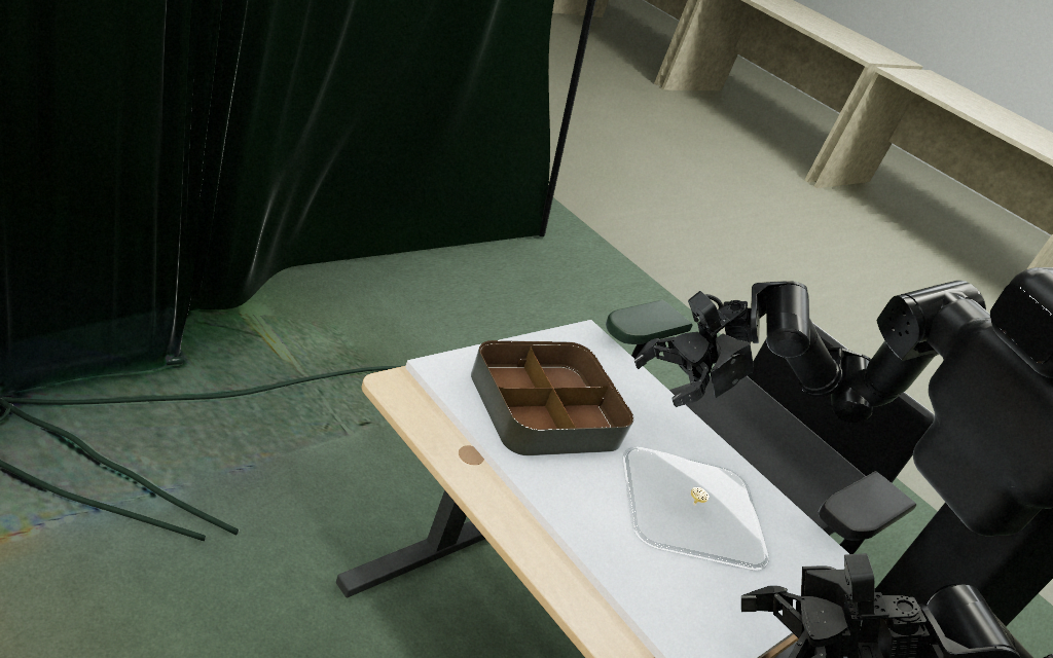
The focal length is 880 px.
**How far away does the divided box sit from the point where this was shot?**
178 cm

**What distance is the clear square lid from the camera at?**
161 cm

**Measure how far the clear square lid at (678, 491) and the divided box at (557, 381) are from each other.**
33 cm

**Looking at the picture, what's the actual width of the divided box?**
28 cm

